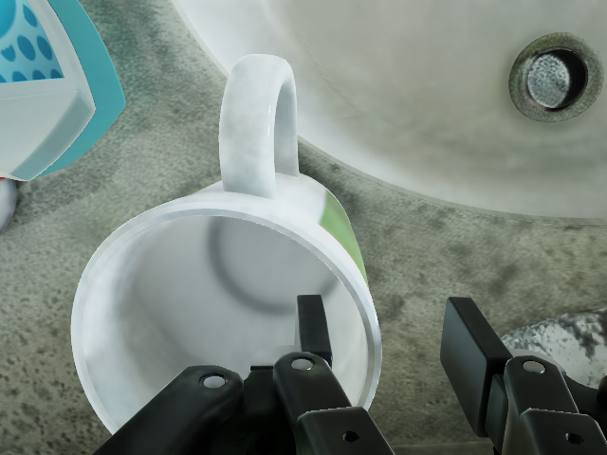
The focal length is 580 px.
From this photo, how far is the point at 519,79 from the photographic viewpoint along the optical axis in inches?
15.08

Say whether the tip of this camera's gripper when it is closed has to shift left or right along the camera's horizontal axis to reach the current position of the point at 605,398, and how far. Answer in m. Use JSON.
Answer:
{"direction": "right", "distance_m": 0.040}

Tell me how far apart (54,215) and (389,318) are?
0.170m

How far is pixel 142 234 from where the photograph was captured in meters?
0.175

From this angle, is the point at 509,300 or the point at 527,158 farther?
the point at 527,158

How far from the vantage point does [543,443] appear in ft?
0.308

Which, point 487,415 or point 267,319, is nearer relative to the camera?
point 487,415

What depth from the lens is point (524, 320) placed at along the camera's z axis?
271 millimetres

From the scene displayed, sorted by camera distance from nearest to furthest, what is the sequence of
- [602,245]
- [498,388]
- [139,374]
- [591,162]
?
[498,388] → [139,374] → [602,245] → [591,162]

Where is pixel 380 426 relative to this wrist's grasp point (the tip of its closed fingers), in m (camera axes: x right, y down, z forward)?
(0.017, 0.072, 0.123)

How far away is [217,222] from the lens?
0.266 metres

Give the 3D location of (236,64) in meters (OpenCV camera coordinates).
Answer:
(-0.019, -0.047, 0.168)

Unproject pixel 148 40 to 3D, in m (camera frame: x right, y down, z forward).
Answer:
(-0.068, -0.082, 0.254)

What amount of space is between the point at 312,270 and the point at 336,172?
0.047m

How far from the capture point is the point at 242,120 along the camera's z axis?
0.527 ft

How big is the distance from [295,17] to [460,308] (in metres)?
0.241

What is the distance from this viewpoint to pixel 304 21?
0.348 meters

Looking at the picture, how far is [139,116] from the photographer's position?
26.4cm

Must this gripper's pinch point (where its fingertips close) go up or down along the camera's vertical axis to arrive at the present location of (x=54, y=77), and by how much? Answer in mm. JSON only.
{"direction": "up", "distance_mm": 81}

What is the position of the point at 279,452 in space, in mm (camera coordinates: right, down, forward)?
(-5, 47, 120)

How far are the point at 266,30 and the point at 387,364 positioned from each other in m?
0.195

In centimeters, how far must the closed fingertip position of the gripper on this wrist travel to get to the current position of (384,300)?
10.5

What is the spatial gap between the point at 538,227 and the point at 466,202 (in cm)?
4.0

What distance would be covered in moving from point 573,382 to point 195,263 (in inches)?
6.49

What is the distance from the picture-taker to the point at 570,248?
25.9cm

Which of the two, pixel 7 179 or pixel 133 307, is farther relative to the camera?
pixel 7 179

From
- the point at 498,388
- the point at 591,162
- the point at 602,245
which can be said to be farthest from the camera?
the point at 591,162
